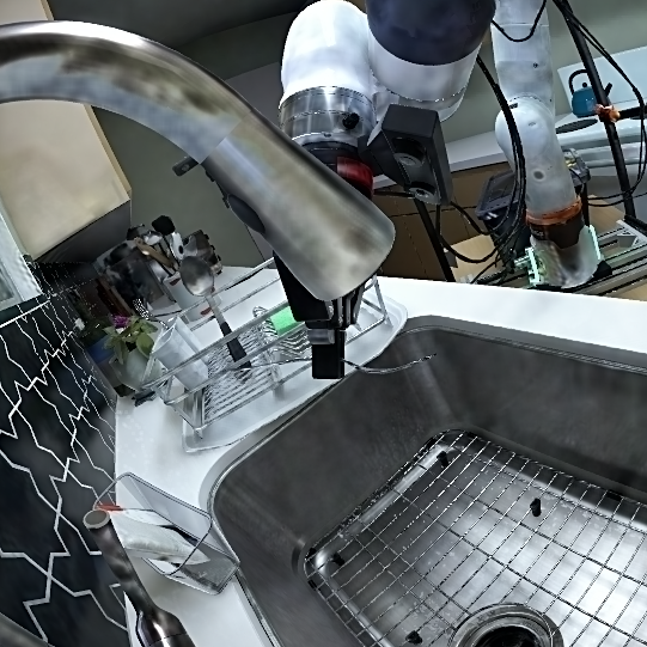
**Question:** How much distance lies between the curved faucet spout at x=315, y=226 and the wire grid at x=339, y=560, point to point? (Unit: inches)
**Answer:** Looks like 22.1 in.

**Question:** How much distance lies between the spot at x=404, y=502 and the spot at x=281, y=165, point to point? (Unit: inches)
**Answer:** Looks like 23.5 in.

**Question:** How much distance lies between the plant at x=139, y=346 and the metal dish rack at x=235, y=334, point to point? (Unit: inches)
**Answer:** Looks like 16.0 in.

